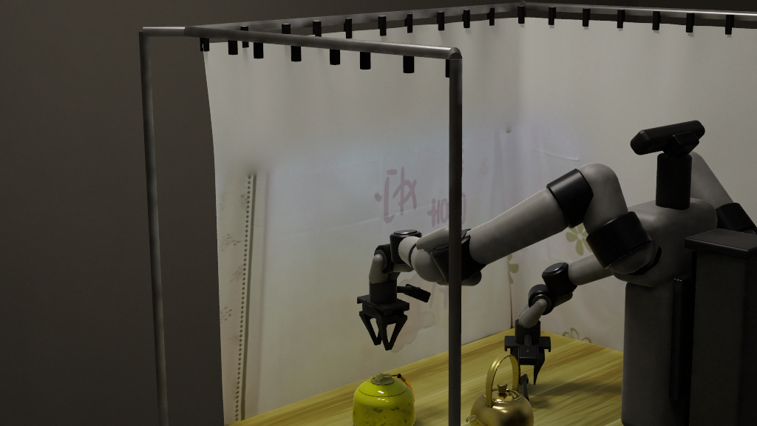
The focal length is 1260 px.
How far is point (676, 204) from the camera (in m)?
2.22
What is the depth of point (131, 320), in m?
3.68
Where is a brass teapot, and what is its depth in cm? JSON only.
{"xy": [505, 417], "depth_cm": 250.9}
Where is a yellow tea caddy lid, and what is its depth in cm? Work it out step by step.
Location: (376, 389)
Opposite edges: (360, 384), (410, 384)
Size in the image = 410 - 360 = 50 px
Physical size ≈ 10.9 cm
Depth = focal length · physical size / size in the image = 1260 · 10.9 / 50 = 274.7 cm
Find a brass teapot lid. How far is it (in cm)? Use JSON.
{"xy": [497, 396], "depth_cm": 254.5}
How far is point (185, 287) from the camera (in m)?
3.79
